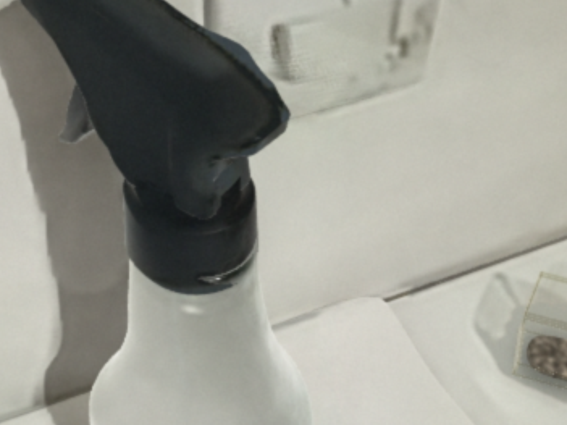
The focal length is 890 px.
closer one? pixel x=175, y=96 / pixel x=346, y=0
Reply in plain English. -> Pixel x=175, y=96 is closer to the camera.
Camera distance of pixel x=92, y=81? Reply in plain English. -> I'd estimate 194 millimetres.
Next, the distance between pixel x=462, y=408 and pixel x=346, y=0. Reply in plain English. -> Around 202 millimetres.
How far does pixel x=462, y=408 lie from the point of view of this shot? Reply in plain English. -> 401 millimetres, roughly.
